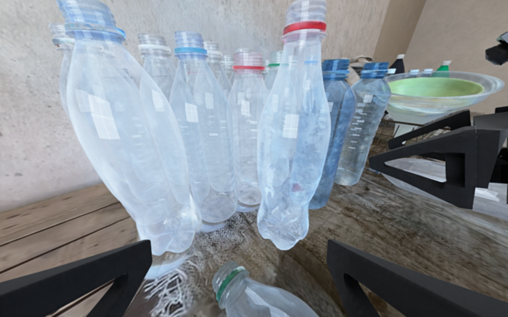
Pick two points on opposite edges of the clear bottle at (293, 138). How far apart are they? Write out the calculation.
Real size ~ 20.6 cm
Opposite edges: (293, 1), (293, 245)
Apparent size = 245 - 1 = 244 px
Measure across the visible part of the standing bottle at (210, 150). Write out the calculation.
Real size ~ 20.9 cm
Opposite edges: (181, 30), (227, 218)
Apparent size = sqrt((227 - 181)**2 + (218 - 30)**2) = 194 px
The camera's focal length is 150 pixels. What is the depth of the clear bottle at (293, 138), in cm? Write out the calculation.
Depth = focal length * real size / apparent size = 150 * 20.6 / 244 = 12.7 cm
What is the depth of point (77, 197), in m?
0.270
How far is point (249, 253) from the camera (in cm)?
17.8
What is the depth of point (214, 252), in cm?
17.9
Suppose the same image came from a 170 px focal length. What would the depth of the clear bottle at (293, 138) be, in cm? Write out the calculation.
Depth = focal length * real size / apparent size = 170 * 20.6 / 244 = 14.4 cm
